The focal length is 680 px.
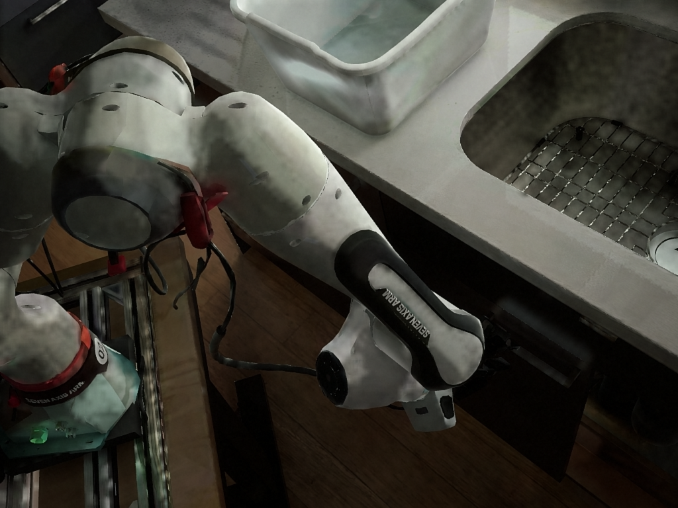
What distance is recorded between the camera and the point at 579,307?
885mm

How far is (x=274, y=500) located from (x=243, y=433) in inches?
10.31

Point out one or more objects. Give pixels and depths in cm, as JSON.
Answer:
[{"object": "sink bottom grid", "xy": [579, 132], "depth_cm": 129.8}]

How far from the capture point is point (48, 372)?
0.891 metres

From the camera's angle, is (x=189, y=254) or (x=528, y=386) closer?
(x=528, y=386)

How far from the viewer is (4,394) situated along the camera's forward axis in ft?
3.266

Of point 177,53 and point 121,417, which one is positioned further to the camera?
point 121,417

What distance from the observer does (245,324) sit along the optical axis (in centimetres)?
201.5

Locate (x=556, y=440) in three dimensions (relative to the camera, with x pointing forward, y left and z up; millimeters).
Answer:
(1343, -427, -367)

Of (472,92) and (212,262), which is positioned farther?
(212,262)

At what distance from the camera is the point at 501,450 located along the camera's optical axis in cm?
167.7

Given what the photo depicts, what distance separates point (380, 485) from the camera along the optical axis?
1685 millimetres

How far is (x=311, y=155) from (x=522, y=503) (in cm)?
126.4

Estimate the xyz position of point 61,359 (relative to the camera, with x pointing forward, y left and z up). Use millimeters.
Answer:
(895, 362, -138)

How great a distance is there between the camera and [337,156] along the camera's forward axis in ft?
3.590

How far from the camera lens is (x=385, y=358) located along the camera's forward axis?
84.3cm

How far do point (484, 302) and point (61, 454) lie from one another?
69.4cm

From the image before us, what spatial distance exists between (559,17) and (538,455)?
2.957ft
